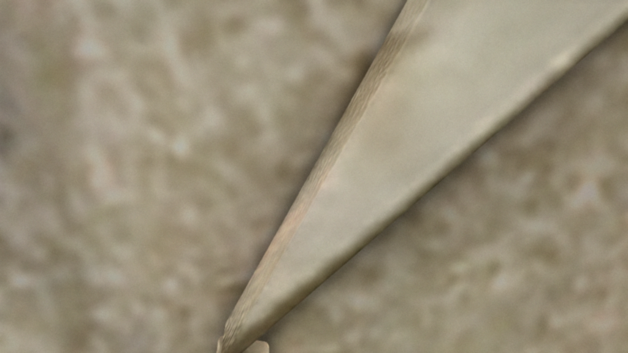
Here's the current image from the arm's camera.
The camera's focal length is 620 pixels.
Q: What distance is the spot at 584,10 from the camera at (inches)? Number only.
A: 3
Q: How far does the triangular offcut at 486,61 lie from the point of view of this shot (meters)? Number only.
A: 0.08
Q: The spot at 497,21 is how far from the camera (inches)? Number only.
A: 3
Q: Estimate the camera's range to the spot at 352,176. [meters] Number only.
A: 0.09
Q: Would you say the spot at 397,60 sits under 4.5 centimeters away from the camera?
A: No.
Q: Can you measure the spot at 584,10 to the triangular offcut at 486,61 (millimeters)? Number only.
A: 14
